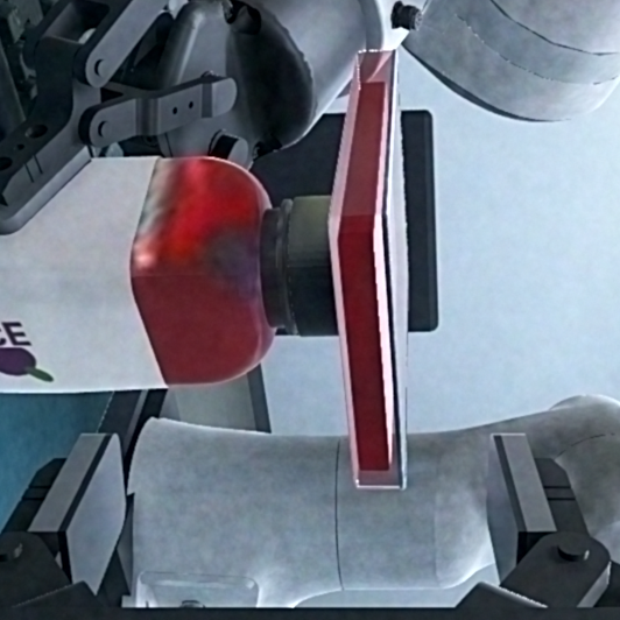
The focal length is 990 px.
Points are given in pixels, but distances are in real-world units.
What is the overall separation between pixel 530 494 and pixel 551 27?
281 millimetres

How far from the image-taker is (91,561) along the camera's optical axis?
18.7 centimetres

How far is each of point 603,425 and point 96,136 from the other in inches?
19.81

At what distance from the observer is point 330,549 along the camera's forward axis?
669 mm

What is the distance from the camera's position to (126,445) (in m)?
0.708

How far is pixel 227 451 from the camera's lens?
2.292 feet

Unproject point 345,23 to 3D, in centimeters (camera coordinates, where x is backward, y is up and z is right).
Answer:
(-37.2, 10.9, 1.4)

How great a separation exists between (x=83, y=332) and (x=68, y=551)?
12.2 cm

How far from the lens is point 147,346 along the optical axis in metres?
0.291

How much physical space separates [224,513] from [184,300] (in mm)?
422

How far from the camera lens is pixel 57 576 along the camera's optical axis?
15.8 cm

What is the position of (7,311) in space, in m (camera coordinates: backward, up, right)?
(-0.283, 0.000, -0.085)

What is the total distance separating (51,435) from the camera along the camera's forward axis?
0.568m

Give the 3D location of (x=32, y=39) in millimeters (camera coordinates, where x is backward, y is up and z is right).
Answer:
(-296, 80, -82)

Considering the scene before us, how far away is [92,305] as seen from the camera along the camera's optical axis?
27.9 cm

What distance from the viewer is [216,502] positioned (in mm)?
675
